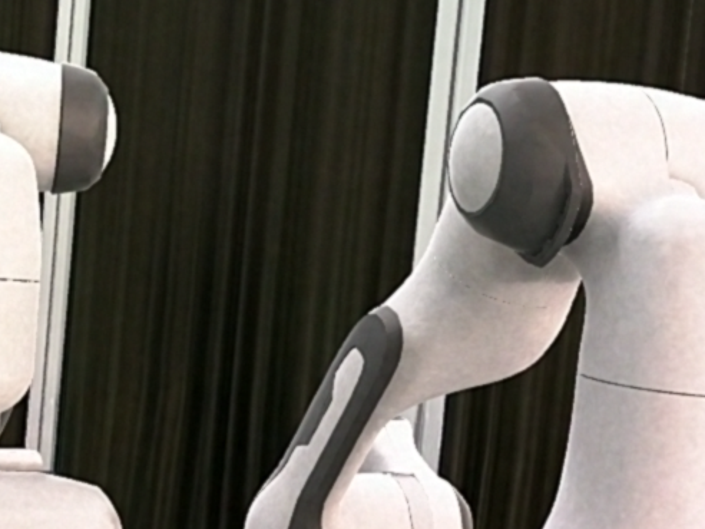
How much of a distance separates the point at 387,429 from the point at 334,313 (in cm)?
75.3

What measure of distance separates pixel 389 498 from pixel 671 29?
3.214 ft

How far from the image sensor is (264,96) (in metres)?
2.017

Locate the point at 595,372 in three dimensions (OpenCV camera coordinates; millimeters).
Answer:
(140, 62, 880)

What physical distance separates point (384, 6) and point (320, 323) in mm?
422

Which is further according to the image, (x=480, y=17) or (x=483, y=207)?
(x=480, y=17)

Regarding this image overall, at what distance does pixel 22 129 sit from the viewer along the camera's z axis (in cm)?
113.5

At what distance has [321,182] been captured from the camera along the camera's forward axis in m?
1.997

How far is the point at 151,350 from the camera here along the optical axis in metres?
2.096

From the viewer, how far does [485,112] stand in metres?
0.919

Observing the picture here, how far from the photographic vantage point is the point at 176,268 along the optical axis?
81.69 inches

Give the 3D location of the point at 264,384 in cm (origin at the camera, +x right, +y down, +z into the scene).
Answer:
(-11.9, 16.2, 204.1)

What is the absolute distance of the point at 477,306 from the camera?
1054mm

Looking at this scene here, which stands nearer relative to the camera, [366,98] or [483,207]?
[483,207]

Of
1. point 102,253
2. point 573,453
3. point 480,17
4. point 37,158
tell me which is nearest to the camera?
point 573,453

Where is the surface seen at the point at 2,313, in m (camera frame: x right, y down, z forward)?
(-0.245, 0.034, 1.056)

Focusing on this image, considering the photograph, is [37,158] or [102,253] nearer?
[37,158]

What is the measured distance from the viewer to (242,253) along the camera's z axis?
2.043m

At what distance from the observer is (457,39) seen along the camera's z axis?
192.9 centimetres

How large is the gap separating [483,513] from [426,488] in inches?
31.86

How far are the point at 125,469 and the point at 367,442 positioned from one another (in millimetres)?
1077

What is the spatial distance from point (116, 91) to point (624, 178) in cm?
129.8

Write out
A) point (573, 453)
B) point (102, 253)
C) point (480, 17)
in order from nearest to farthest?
point (573, 453)
point (480, 17)
point (102, 253)
